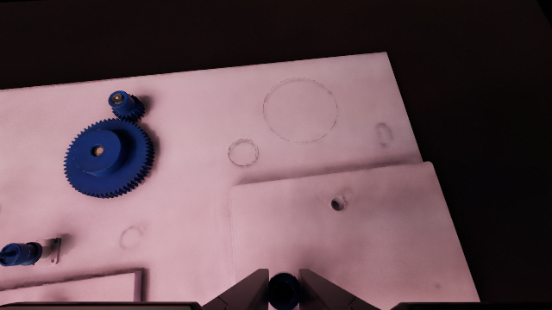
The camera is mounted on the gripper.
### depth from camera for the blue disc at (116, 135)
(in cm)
18.2 cm

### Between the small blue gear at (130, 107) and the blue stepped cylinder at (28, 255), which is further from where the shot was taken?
The small blue gear

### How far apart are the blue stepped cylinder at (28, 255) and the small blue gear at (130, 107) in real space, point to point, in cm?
11.5 cm

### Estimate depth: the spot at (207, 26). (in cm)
25.0 cm

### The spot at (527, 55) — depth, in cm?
24.2 cm

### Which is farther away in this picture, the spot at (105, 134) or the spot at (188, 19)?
The spot at (188, 19)

